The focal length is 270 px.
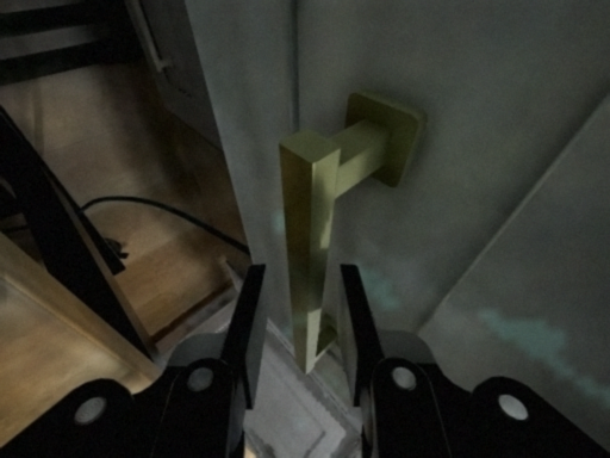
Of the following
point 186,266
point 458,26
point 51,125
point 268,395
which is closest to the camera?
point 458,26

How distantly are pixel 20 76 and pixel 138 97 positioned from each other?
209 mm

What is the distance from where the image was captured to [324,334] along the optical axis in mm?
161

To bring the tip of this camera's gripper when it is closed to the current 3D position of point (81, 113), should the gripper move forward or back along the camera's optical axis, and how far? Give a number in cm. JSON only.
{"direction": "forward", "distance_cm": 52.7}

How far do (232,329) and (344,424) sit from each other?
1131 millimetres

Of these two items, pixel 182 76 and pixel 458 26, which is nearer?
pixel 458 26

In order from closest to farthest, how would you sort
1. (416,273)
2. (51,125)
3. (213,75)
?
(416,273)
(213,75)
(51,125)

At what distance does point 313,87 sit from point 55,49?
29.41 inches

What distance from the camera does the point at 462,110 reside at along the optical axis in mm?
53

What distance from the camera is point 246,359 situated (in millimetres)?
62

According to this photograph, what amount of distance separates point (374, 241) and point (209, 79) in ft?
0.311

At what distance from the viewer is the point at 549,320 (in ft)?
0.191

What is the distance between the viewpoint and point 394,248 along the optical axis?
0.088 m

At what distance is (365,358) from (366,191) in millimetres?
47

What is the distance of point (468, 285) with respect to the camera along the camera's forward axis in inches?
2.73

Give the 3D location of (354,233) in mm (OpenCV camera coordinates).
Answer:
(18, 2, 101)

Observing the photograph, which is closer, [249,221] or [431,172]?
[431,172]

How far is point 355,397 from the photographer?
69mm

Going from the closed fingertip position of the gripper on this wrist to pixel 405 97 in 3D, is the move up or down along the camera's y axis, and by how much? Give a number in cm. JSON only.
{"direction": "up", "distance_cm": 5.0}

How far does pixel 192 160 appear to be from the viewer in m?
0.714

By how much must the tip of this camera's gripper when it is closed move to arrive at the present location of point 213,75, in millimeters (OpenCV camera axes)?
(-36, -82, 9)

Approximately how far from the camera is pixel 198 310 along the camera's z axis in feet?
4.446

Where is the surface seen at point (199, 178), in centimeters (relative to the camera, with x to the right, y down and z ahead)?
(-29.2, -14.0, 75.4)

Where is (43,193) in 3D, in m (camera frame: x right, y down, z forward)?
(-0.437, -0.059, 0.456)

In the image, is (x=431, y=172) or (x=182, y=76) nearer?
(x=431, y=172)

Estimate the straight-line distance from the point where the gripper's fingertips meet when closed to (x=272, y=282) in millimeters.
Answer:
111
